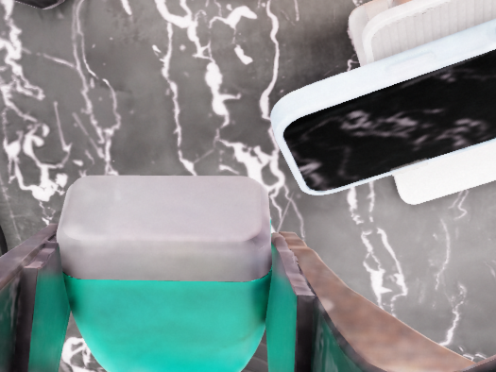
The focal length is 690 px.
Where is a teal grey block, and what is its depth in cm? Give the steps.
Position in the image: (154, 295)
Edges: (64, 279), (270, 279)
Size in the image = 270 − 64 = 206 px
Real size ≈ 4.1 cm
Distance = focal length × real size / size in the image = 690 × 4.1 / 206 = 13.7 cm
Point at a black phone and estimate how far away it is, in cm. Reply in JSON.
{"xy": [464, 74], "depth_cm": 26.1}
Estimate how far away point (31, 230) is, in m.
0.430
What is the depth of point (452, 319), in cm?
40.7
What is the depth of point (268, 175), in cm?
39.6
